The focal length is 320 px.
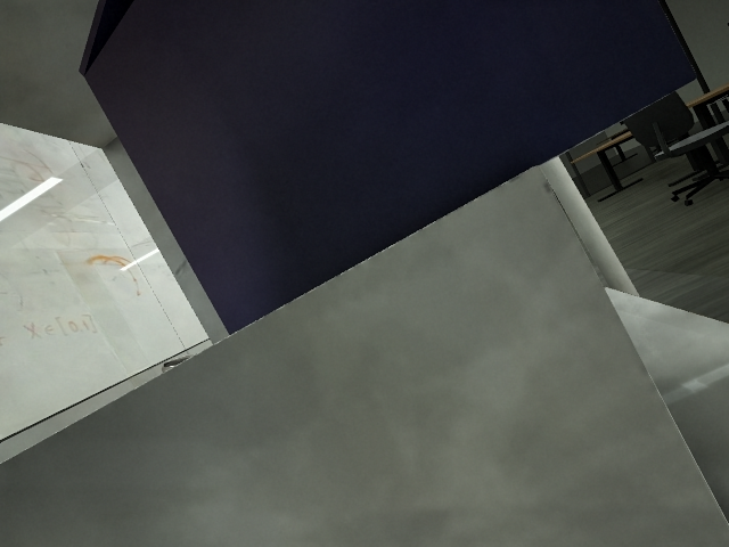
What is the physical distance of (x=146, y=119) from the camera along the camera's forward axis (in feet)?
0.35

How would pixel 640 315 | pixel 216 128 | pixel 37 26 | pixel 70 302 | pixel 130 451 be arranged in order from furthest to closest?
pixel 70 302 → pixel 37 26 → pixel 640 315 → pixel 216 128 → pixel 130 451

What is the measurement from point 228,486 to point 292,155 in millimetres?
82

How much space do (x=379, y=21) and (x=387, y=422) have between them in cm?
8.8

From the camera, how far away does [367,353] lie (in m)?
0.06

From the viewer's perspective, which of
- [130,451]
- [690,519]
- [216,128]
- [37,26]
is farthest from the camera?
[37,26]

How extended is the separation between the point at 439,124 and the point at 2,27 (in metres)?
0.27

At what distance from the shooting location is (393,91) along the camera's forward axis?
0.08m

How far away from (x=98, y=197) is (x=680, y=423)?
1.82 meters

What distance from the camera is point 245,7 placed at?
8.6 cm

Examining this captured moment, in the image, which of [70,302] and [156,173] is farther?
[70,302]

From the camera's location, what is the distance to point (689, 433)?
0.244 feet

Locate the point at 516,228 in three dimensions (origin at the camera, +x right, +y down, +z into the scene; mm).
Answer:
(24, -7, 52)

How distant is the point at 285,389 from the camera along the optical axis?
0.212 ft

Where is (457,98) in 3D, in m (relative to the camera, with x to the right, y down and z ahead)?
(0.021, -0.039, 0.073)

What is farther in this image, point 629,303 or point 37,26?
point 37,26

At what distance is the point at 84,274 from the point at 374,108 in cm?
146.2

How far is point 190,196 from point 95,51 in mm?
59

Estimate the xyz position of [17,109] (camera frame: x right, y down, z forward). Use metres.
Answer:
(-0.249, -0.117, 0.233)

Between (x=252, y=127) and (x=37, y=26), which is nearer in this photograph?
(x=252, y=127)

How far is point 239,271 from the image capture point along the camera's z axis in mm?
106

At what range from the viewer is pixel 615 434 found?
0.05 metres

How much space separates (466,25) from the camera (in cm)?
6.9
